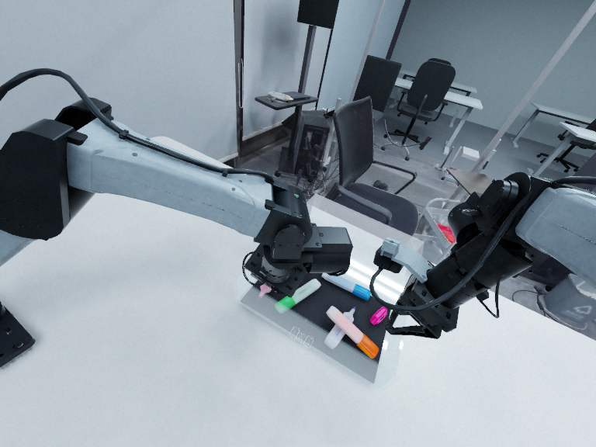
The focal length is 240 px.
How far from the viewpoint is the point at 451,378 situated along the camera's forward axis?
1.501 feet

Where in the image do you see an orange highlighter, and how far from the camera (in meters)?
(355, 330), 0.461 meters

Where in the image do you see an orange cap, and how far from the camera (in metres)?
(366, 349), 0.445 metres

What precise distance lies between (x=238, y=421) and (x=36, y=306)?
0.415 m

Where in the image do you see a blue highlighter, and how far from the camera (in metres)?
(348,285), 0.551 metres

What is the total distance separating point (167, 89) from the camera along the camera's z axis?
135.3 cm

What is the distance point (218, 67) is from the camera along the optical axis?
1.578 meters

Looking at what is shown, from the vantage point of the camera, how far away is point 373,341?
1.564 ft

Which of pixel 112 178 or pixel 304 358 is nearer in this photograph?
pixel 112 178

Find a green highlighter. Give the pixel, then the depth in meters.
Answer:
(308,288), 0.528 meters

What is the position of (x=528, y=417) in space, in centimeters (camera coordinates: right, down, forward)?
(41.6, 35.0, 42.9)

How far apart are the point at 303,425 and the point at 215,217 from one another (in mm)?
349

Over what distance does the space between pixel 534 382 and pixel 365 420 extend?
37.9cm

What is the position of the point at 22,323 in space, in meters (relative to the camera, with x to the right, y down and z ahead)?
(-0.467, 0.171, 0.403)

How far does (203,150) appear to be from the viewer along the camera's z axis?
1.789 meters

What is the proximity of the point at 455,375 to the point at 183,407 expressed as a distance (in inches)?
19.34

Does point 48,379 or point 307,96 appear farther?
point 307,96

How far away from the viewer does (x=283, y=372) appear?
0.415 metres

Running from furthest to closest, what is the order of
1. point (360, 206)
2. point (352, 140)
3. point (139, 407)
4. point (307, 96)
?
point (307, 96) → point (360, 206) → point (352, 140) → point (139, 407)

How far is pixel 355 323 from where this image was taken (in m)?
0.499

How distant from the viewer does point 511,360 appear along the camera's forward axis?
0.507m
